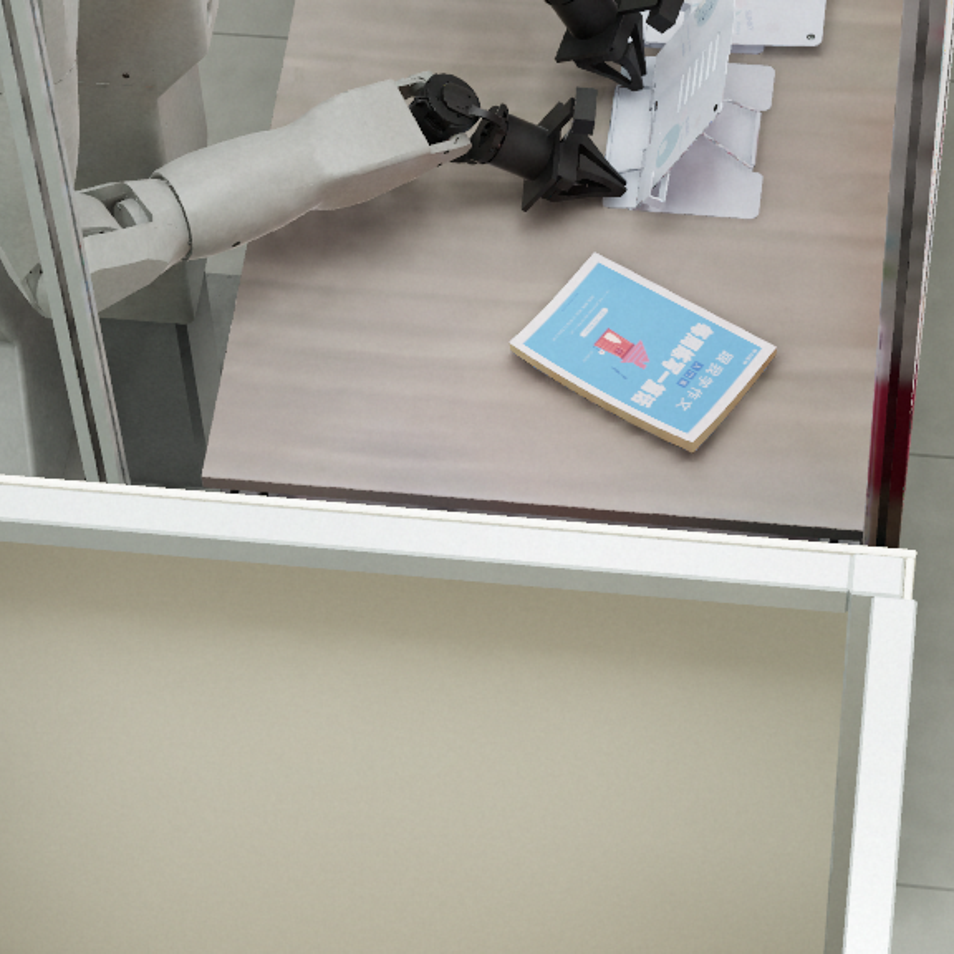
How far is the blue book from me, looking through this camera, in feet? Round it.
13 feet
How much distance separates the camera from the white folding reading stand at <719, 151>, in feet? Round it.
14 feet
